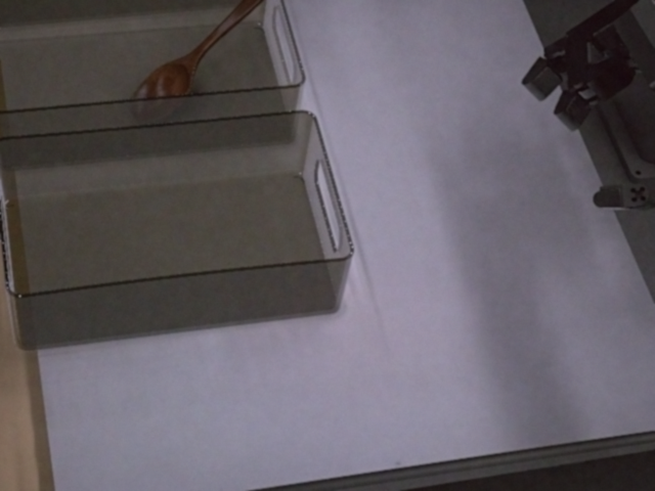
Estimate how far the brown wooden spoon at [160, 85] lies from the surface at [47, 356] in the physical scene.
[A] 112 mm [B] 453 mm [C] 284 mm [D] 178 mm
[C]
What's the camera depth reading for the translucent basket at [146, 232]?
[A] 1759 mm [B] 1136 mm
[B]
Guess how far the brown wooden spoon at [160, 85] is from the lens.
[A] 1221 mm [B] 2204 mm [C] 676 mm
[A]
What is the distance between the camera and the surface at [222, 353]?
[A] 1078 mm [B] 2023 mm
[A]
Find the real distance, not the image one, between the surface at [476, 303] and the translucent basket at [146, 232].
[A] 2752 mm [B] 1276 mm [C] 592 mm [D] 274 mm
[D]
